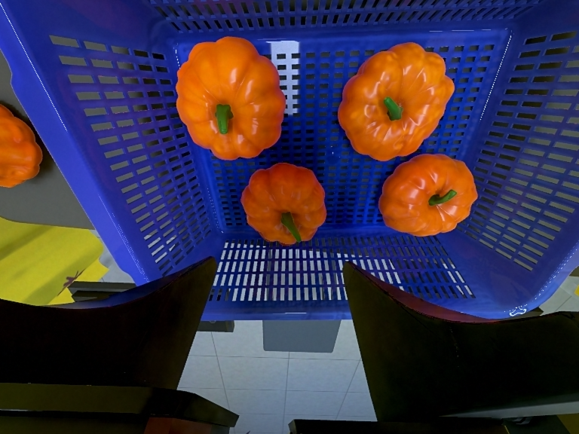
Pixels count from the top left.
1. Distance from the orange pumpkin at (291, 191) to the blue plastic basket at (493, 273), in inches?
8.1
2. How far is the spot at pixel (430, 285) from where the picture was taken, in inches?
8.2
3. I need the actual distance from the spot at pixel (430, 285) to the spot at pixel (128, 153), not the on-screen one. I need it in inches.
10.7
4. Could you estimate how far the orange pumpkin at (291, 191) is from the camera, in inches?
7.4
